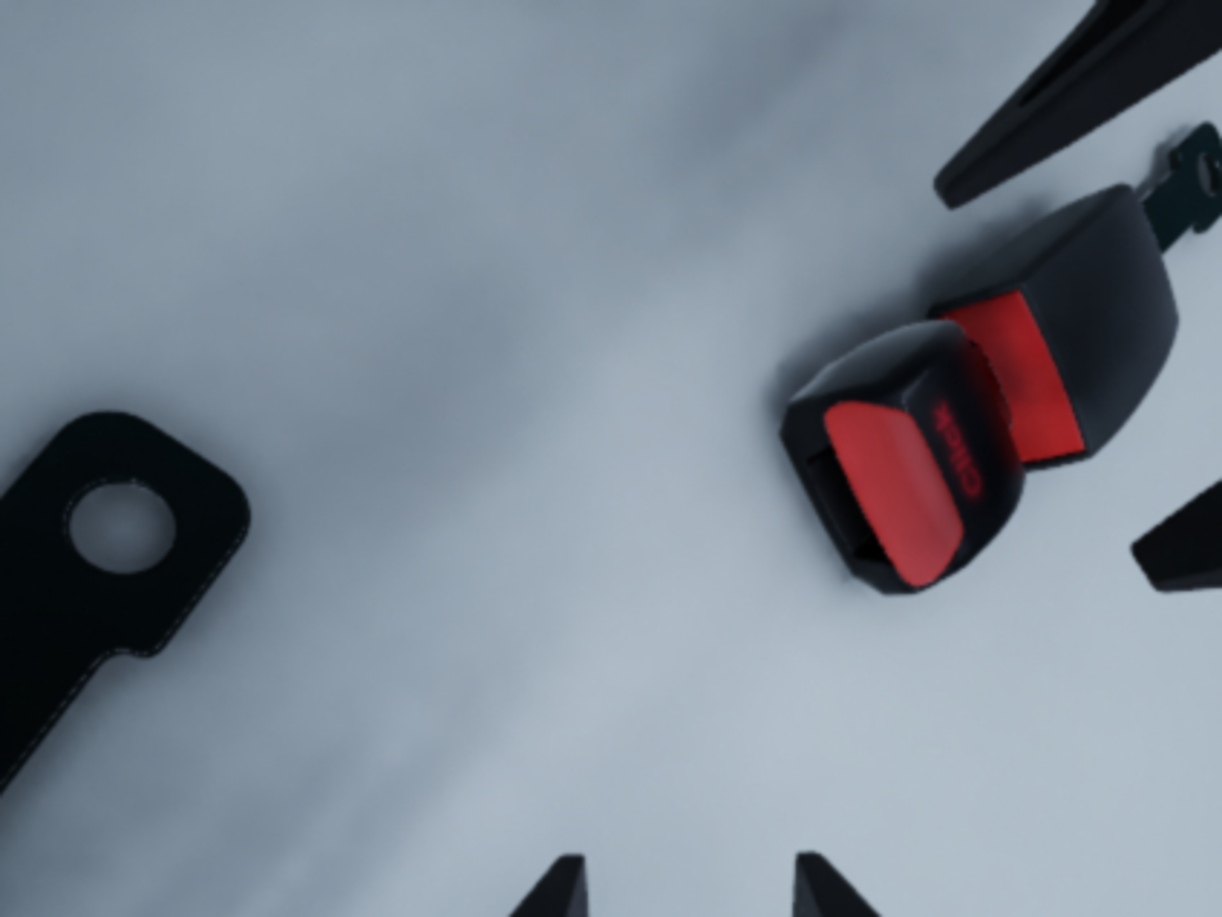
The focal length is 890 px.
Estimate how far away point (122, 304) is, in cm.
13.8
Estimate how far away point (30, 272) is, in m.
0.132
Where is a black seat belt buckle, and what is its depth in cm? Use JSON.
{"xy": [1059, 307], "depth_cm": 20.6}
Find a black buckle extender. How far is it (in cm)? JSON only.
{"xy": [851, 436], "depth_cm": 18.7}
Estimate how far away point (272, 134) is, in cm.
15.0
